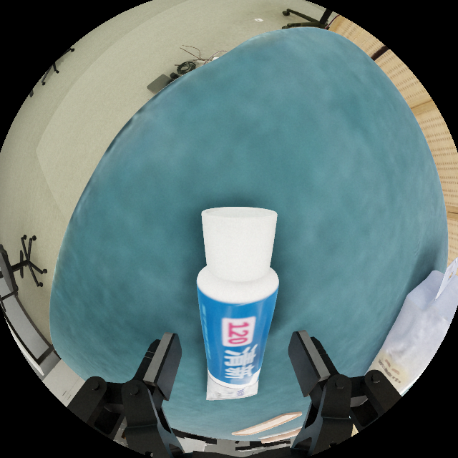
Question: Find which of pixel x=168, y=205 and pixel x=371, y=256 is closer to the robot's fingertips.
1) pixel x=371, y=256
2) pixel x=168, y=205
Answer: 2) pixel x=168, y=205

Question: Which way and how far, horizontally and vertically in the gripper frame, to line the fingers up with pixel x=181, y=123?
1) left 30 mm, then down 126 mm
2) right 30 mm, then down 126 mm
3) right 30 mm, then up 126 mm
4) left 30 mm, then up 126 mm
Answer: 4) left 30 mm, then up 126 mm

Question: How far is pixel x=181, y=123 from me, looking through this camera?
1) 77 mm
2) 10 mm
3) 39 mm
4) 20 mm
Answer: 1) 77 mm

